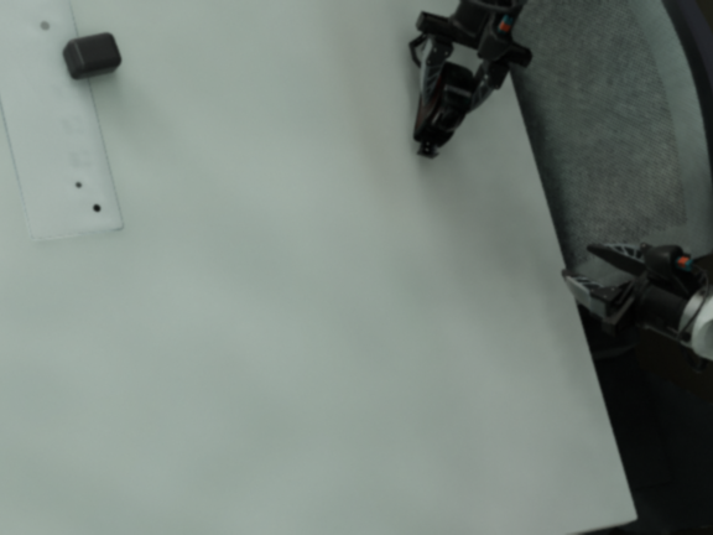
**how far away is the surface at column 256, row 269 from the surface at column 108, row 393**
0.25 m.

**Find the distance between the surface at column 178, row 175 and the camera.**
2.57 m.

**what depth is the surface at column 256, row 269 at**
2.57 m.

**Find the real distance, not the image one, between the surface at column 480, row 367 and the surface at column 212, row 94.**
0.46 m.

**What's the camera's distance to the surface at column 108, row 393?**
2.44 m.

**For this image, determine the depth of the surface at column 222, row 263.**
2.55 m.

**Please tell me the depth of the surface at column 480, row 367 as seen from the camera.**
2.65 m.

